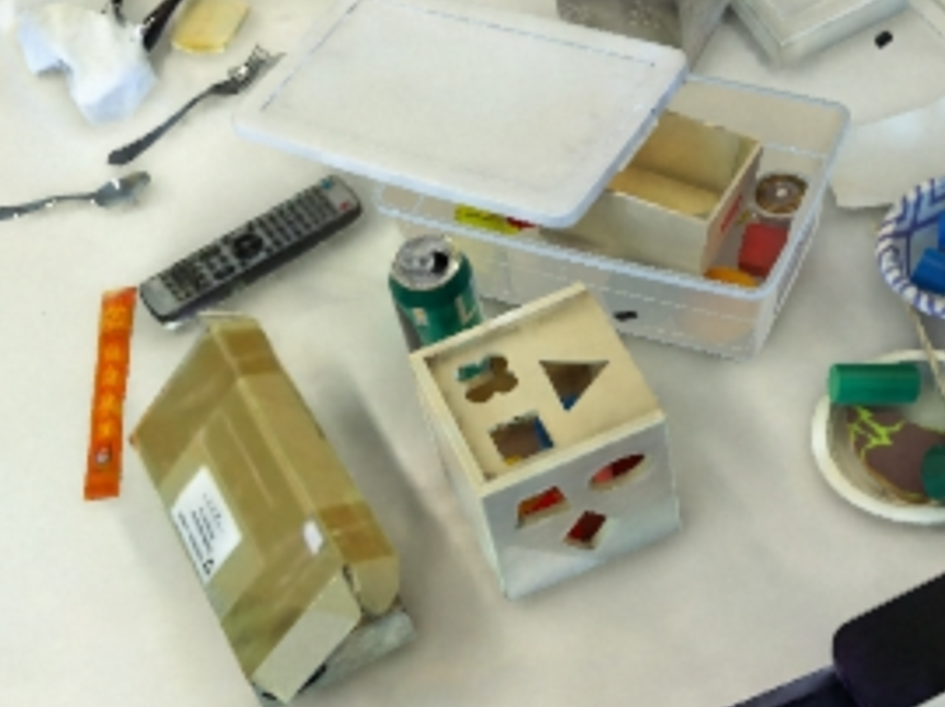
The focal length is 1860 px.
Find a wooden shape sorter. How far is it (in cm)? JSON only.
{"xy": [495, 404], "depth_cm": 129.9}
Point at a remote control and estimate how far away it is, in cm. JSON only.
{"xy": [208, 288], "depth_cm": 157.2}
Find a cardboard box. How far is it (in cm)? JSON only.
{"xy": [218, 439], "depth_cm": 138.2}
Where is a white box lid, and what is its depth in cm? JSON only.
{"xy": [376, 68], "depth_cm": 154.7}
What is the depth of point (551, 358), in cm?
131.1
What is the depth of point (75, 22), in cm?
179.2
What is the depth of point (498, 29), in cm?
154.1
